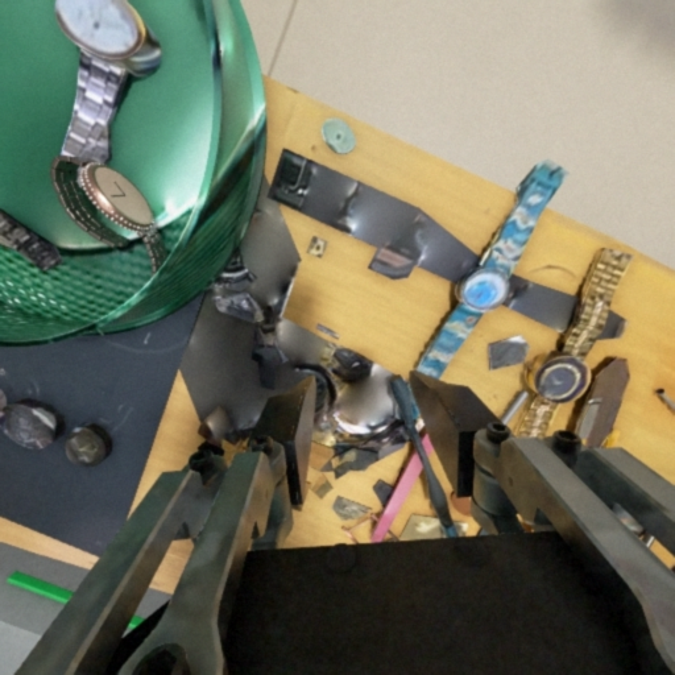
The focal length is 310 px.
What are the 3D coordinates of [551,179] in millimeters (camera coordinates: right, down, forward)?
(128, -94, 185)

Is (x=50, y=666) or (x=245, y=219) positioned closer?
(x=50, y=666)

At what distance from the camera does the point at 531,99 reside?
0.389m

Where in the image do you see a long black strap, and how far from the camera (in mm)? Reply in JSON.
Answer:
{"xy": [301, 187], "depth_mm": 191}

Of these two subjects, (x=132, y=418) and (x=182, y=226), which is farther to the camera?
(x=132, y=418)

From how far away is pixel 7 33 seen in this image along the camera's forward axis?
174 millimetres

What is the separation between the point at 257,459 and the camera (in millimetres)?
60

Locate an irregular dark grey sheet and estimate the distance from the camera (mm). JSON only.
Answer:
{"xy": [367, 406], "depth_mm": 229}

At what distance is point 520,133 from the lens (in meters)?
0.399

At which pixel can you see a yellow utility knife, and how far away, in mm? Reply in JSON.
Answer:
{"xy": [603, 406], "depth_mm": 216}

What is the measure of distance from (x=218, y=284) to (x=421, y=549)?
0.198 meters

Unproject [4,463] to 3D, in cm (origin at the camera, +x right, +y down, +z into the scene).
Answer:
(-27.0, 10.2, 25.2)

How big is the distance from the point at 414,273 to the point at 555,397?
126 millimetres

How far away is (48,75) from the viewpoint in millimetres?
179

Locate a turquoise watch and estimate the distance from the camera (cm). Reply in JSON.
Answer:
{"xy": [472, 292], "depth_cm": 19.1}

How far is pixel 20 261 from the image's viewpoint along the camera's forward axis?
206 mm

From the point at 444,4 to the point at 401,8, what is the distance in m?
0.051

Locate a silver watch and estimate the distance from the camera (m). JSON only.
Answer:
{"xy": [104, 38], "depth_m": 0.159}

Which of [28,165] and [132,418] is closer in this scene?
[28,165]

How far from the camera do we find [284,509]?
0.074 metres

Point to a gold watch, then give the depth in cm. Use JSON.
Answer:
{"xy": [550, 380], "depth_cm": 20.5}

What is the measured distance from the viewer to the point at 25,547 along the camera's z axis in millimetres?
278

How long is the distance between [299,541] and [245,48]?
13.58 inches
